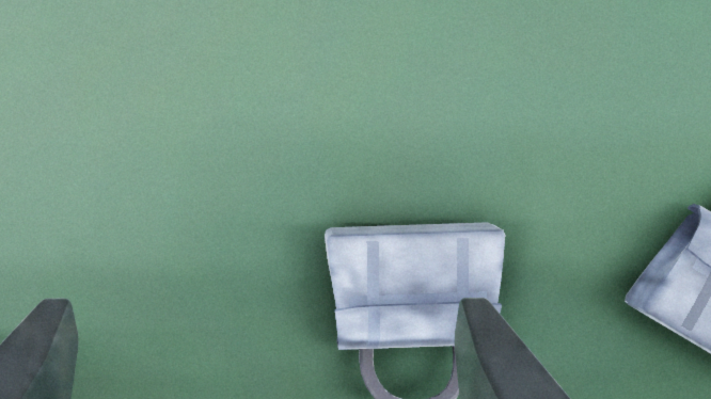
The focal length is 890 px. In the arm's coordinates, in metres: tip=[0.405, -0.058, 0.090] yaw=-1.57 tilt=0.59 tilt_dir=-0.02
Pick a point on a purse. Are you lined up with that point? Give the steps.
Purse: pixel (693, 287)
Spot straight below the gripper: (273, 237)
Error right in the picture ≈ 0.108 m
Error up in the picture ≈ -0.010 m
Picture right, in the arm's axes = (cos(yaw), sin(yaw)) = (cos(-1.57), sin(-1.57)) = (0.001, -1.000)
Picture up, in the arm's axes = (-sin(yaw), cos(yaw)) = (1.000, 0.001)
Move = error right × picture right + error up × picture up = 0.108 × (0.001, -1.000) + (-0.010) × (1.000, 0.001) = (-0.010, -0.108) m
New position = tip + move = (0.405, -0.058) + (-0.010, -0.108) = (0.395, -0.166) m
Length of the move = √((-0.010)² + (-0.108)²) = 0.108 m
Lined up (within 0.02 m)? 0.108 ≥ 0.02, so no
